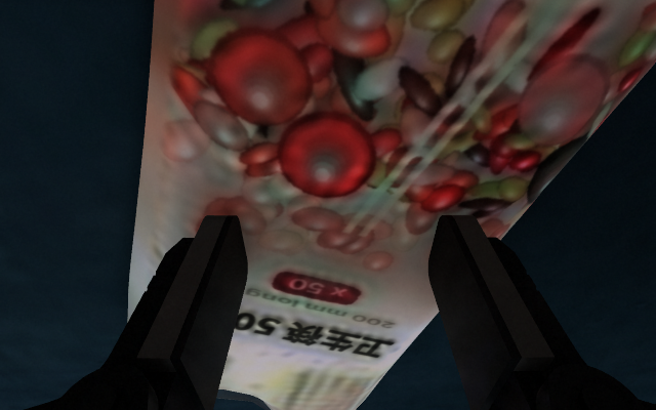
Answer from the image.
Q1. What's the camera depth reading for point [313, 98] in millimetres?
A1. 67

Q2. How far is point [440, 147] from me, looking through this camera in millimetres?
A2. 74

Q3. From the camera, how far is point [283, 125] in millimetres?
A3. 70

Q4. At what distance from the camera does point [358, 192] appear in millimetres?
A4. 81

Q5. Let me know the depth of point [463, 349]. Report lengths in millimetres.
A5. 69

